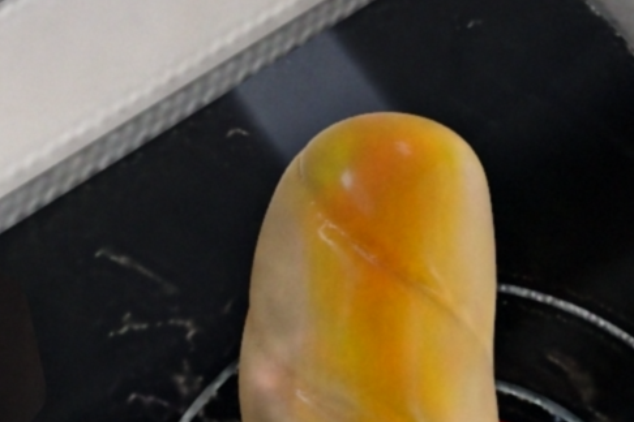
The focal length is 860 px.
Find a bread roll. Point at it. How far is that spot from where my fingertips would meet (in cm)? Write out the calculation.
Where the fingertips would meet: pixel (345, 338), depth: about 7.5 cm
Bread roll: pixel (359, 367), depth: about 9.8 cm
Forward = object depth - fingertip depth = 9.8 - 7.5 = 2.3 cm
Right of the fingertips: about -0.1 cm
Down from the fingertips: about 0.6 cm
Distance = sqrt(forward^2 + right^2 + down^2) = sqrt(2.3^2 + (-0.1)^2 + 0.6^2) = 2.4 cm
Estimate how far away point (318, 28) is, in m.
0.145
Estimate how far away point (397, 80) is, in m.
0.142
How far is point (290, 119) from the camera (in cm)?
14.0
